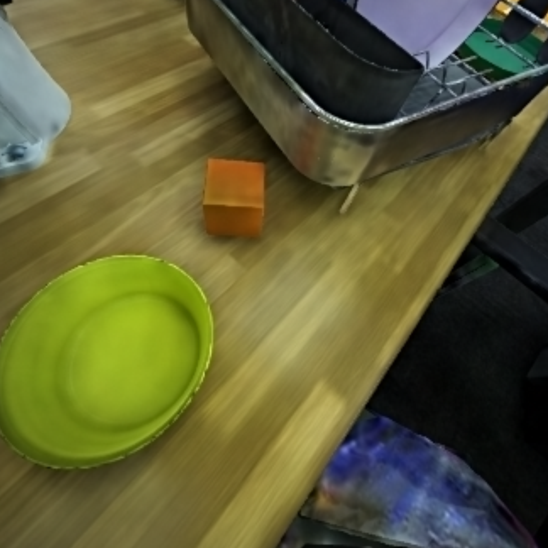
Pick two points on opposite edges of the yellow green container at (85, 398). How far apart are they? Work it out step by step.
True size ≈ 12.2 cm
Edges: (33, 295), (167, 429)
Size in the image = √((167 - 33)² + (429 - 295)²) = 190 px
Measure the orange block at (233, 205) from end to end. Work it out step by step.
True size ≈ 6.8 cm
Edges: (233, 160), (233, 234)
Size in the image = 234 - 160 = 74 px
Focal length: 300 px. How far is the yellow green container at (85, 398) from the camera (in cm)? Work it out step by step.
Depth = focal length · true size / size in the image = 300 · 12.2 / 190 = 19.3 cm
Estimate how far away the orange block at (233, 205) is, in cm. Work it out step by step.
Depth = focal length · true size / size in the image = 300 · 6.8 / 74 = 27.6 cm
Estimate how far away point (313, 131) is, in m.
0.225
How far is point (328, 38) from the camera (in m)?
0.194
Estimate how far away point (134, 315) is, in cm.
24.3
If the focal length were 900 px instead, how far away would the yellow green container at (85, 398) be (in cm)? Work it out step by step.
Depth = focal length · true size / size in the image = 900 · 12.2 / 190 = 57.8 cm
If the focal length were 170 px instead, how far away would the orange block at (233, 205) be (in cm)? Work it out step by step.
Depth = focal length · true size / size in the image = 170 · 6.8 / 74 = 15.6 cm
